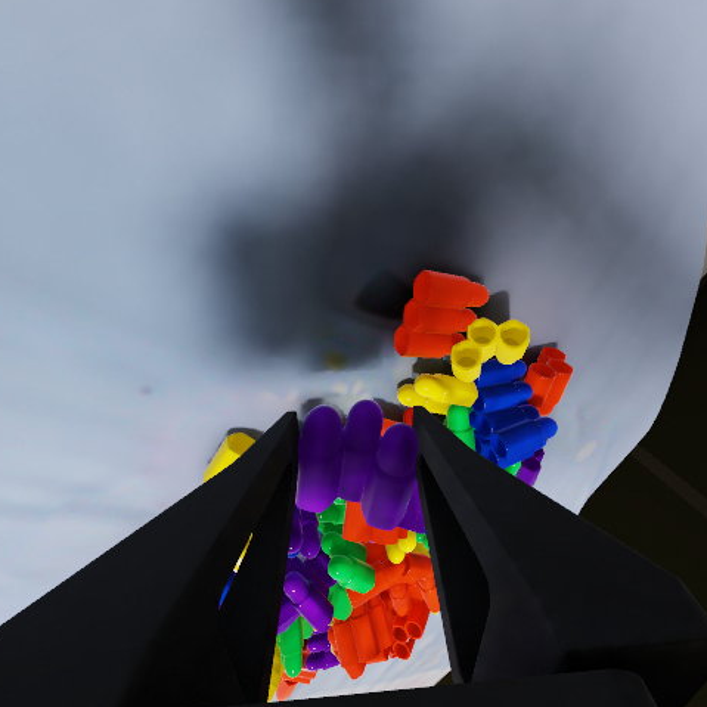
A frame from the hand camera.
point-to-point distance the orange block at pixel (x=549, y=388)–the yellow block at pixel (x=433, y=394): 7.9 cm
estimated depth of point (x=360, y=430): 11.3 cm
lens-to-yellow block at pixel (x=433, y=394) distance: 18.3 cm
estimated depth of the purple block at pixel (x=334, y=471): 11.7 cm
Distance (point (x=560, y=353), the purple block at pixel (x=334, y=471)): 17.9 cm
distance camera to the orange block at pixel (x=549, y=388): 20.6 cm
